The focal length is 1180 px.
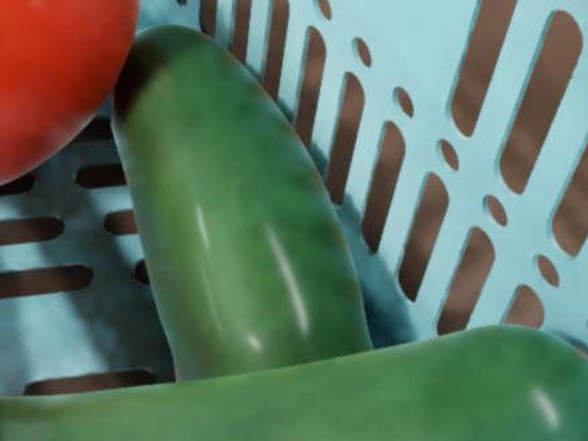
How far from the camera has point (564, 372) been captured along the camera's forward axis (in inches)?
8.34

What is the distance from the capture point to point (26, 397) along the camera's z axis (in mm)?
226

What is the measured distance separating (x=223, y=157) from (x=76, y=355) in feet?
0.22

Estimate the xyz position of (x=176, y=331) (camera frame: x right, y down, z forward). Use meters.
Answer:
(-0.027, 0.025, 0.271)

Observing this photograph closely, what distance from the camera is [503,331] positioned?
0.725 feet

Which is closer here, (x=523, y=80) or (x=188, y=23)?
(x=523, y=80)

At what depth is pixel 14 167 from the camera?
0.29m

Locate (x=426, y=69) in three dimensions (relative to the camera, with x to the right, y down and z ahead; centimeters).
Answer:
(2.7, -3.1, 24.5)

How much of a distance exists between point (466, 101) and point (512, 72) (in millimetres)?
139

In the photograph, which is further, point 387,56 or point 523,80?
point 387,56

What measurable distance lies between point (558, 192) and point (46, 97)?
0.404 feet

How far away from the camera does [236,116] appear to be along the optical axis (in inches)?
11.27

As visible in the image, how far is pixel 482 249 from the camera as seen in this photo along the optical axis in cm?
32.8

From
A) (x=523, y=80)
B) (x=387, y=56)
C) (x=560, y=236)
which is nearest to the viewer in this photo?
(x=523, y=80)

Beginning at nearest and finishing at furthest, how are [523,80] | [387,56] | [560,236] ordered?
[523,80], [387,56], [560,236]

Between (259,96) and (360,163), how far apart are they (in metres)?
0.03

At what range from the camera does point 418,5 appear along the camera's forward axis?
238 millimetres

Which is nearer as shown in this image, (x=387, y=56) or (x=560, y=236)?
(x=387, y=56)

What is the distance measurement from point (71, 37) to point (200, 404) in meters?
0.10

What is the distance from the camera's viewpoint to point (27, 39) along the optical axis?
0.872 feet

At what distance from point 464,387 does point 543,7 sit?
6.8 cm

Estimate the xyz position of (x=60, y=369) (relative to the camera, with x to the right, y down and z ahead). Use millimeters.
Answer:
(-59, 38, 299)

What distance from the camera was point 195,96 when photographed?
0.29 meters
